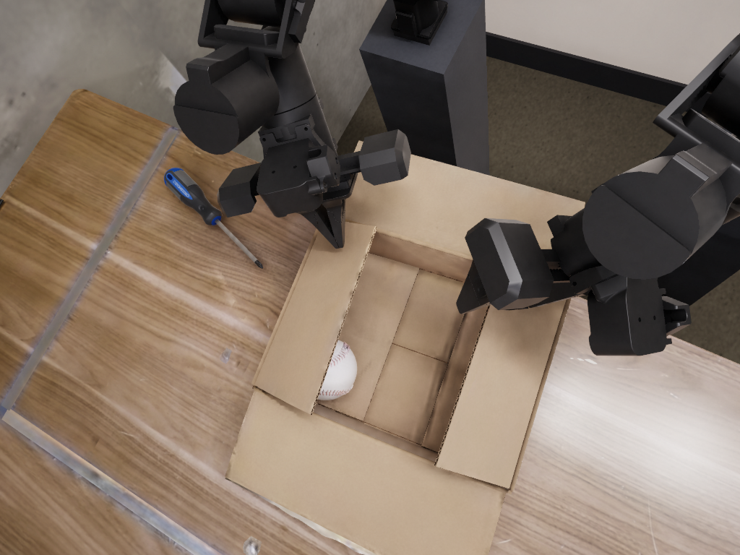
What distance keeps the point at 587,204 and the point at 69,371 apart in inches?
29.11

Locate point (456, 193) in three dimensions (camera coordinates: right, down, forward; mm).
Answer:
(96, -94, 614)

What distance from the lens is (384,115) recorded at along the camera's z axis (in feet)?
3.242

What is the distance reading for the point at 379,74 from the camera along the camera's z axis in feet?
2.844

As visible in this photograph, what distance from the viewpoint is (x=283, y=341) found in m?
0.589

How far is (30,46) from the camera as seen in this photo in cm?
84.0

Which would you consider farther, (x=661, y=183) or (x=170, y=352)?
(x=170, y=352)

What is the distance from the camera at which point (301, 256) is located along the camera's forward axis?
0.748 meters

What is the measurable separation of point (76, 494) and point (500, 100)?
5.021 ft

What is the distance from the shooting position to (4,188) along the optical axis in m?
0.895

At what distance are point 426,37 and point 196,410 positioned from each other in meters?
0.604

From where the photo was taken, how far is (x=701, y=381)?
59.9 centimetres

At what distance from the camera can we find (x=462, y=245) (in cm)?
59.3

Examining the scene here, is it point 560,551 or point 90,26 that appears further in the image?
point 90,26

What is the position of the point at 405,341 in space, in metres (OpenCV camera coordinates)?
(0.043, 0.079, 0.677)

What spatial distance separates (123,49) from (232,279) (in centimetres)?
52.6

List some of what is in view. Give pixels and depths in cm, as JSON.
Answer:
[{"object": "screwdriver", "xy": [184, 192], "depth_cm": 77.9}]

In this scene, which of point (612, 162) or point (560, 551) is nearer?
point (560, 551)
